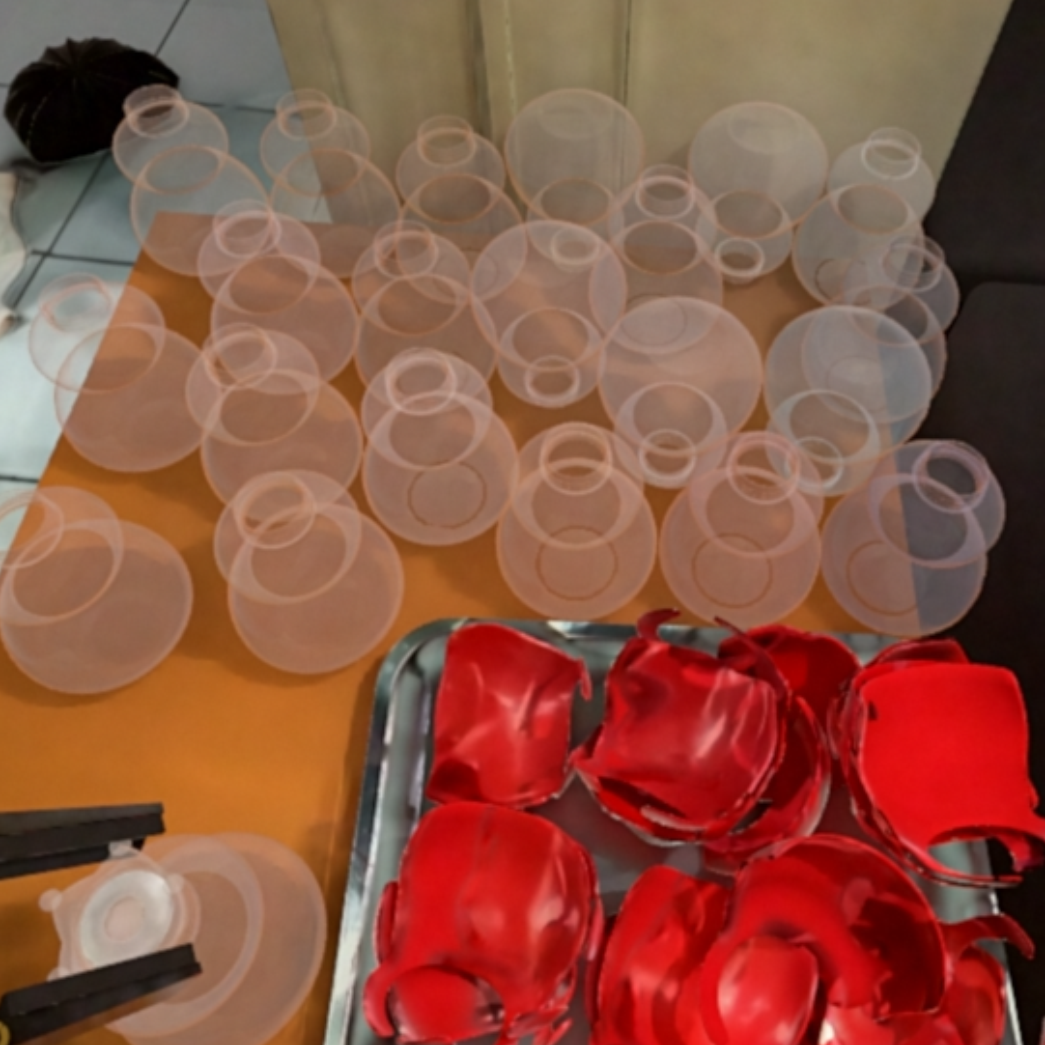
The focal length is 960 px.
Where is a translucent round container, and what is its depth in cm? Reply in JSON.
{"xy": [134, 427], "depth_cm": 60.4}
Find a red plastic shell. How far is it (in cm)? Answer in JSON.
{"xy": [495, 908], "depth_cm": 48.6}
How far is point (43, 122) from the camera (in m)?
1.22
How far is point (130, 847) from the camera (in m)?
0.38
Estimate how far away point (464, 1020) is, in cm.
45.6
